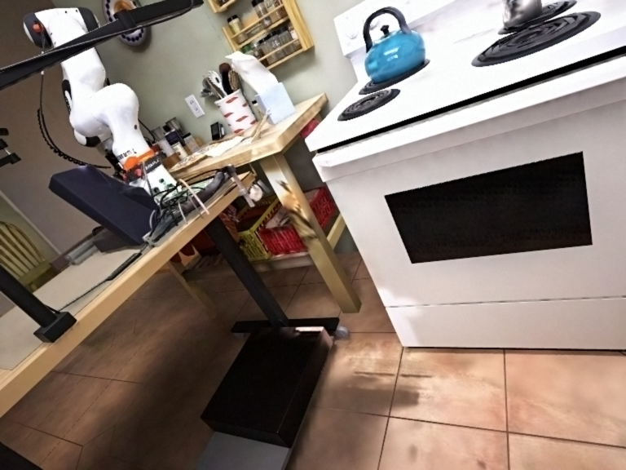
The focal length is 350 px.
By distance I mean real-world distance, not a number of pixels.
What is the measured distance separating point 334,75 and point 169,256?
108.0cm

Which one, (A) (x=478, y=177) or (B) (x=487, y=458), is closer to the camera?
(A) (x=478, y=177)

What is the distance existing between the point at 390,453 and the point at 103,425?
157.6cm

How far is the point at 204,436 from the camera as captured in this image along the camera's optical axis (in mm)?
1511

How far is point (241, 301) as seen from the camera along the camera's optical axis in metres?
2.270

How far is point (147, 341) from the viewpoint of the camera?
2389 millimetres

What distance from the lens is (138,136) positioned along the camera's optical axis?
1196 mm

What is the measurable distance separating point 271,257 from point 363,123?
0.989 meters

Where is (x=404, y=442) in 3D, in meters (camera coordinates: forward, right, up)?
(1.128, 0.292, -0.660)

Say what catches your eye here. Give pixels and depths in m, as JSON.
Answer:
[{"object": "wooden spice shelf", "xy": [291, 13], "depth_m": 1.383}, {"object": "blue kettle", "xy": [389, 61], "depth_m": 1.080}, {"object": "white utensil crock", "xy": [236, 114], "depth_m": 1.709}, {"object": "red crate", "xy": [285, 237], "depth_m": 1.651}]

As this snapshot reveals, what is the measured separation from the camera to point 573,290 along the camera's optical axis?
0.970 m

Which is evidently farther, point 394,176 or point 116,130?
point 116,130

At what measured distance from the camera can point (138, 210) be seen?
3.616 feet

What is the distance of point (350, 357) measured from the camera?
1503 millimetres

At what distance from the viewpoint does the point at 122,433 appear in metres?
1.753

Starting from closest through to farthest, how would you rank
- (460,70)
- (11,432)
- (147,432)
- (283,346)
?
(460,70) → (283,346) → (147,432) → (11,432)

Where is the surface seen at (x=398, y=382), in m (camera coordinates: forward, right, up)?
(1.309, 0.318, -0.544)

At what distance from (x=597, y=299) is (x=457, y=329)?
15.85 inches
